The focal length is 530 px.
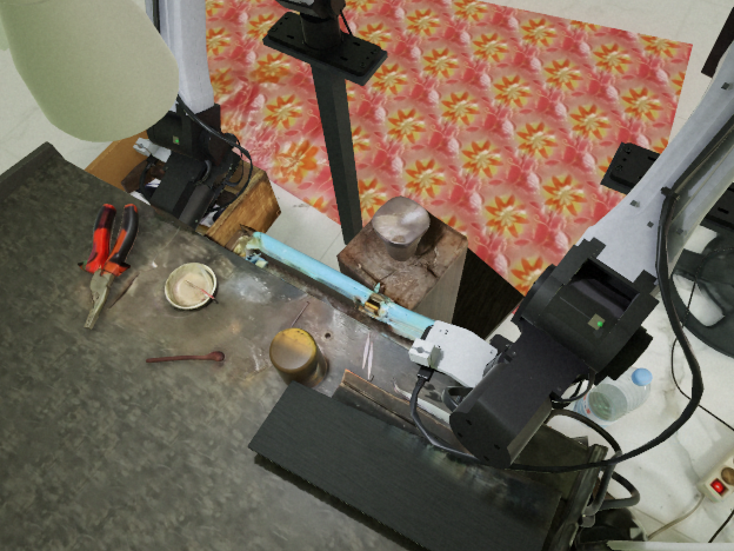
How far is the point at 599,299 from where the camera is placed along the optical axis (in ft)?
1.182

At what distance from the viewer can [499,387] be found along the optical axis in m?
0.380

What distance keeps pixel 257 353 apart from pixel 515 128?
4.293 ft

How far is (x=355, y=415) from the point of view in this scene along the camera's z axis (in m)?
0.604

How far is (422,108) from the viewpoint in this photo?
5.753 feet

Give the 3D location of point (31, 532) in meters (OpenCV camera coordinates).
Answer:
(-0.382, 0.293, 0.615)

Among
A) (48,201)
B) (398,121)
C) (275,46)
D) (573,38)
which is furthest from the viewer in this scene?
(573,38)

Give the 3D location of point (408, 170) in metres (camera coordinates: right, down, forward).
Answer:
(0.131, -0.328, 1.644)

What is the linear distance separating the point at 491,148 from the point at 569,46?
549mm

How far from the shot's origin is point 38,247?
2.591 feet

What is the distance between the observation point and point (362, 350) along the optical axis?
68.7 cm

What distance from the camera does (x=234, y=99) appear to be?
5.980 ft

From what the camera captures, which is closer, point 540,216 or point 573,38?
point 540,216

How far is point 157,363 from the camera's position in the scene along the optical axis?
697mm

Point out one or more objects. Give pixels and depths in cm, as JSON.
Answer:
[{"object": "round cream container", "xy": [179, 296], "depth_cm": 73.4}, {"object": "white power strip", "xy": [724, 480], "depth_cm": 115.9}, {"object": "red handled pliers", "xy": [119, 249], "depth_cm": 75.2}, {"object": "brass cylinder", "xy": [302, 354], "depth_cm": 61.1}, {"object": "anvil", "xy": [406, 223], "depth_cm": 73.6}]

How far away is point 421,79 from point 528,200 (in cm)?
59.2

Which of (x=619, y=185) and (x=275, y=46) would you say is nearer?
(x=619, y=185)

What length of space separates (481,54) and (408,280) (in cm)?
136.1
